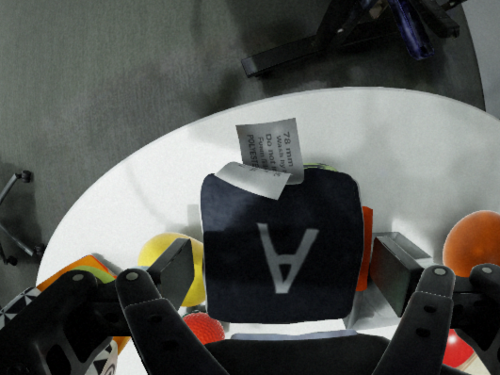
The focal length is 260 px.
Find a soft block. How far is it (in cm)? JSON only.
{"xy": [321, 235], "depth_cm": 10.8}
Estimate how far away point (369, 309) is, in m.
0.146
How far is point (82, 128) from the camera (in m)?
0.902
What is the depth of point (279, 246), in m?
0.109
